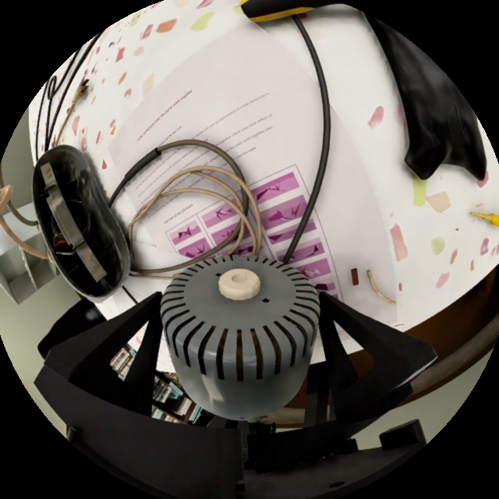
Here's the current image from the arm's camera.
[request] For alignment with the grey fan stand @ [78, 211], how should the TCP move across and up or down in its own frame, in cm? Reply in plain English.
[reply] To line the gripper up with the grey fan stand @ [78, 211] in its own frame, it should move 21.3cm to the left and 4.5cm up.
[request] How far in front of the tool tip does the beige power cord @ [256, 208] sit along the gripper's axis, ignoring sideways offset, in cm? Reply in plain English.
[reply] Along the gripper's pointing direction, the beige power cord @ [256, 208] lies ahead of the fingertips by 3.5cm.
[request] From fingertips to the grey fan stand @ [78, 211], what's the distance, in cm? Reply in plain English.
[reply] The gap from the gripper tips to the grey fan stand is around 23.7cm.
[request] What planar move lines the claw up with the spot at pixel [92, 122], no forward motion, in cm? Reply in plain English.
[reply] For a straight-on approach to the spot at pixel [92, 122], shift the end effector 18.5cm to the left and 15.6cm up.
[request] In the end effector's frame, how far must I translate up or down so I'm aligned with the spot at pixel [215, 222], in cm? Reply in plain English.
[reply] In the tool frame, the vertical correction needed to align with the spot at pixel [215, 222] is 3.0cm up.
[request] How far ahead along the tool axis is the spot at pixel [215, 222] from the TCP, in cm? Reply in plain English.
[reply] The approach depth from the fingertips to the spot at pixel [215, 222] is about 5.4cm.
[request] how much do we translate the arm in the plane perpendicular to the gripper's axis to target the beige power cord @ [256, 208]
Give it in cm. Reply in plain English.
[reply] Relative to where the gripper currently aims, the beige power cord @ [256, 208] lies 1.1cm to the right and 4.7cm up.
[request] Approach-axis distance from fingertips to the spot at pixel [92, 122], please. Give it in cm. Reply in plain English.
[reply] The forward distance from the fingertips along the tool axis to the spot at pixel [92, 122] is 11.7cm.
